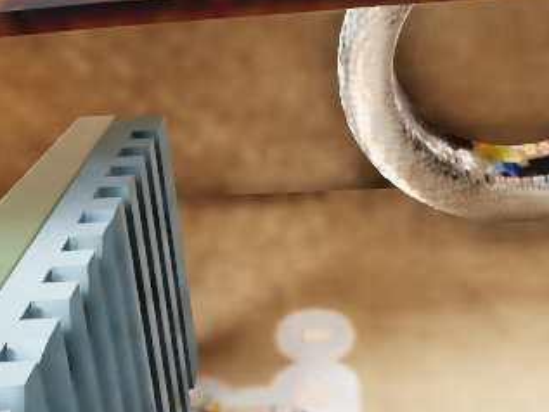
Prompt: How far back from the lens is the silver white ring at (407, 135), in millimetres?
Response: Around 98 mm.

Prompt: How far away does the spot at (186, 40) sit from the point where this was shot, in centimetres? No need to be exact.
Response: 10 cm from the camera.

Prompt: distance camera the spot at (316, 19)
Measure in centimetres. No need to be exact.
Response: I'd estimate 10 cm.

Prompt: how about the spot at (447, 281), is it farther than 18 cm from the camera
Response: no

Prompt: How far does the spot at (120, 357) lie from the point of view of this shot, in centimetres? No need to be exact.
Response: It's about 6 cm away.

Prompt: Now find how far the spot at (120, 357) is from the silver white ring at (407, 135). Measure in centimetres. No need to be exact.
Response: It's about 5 cm.

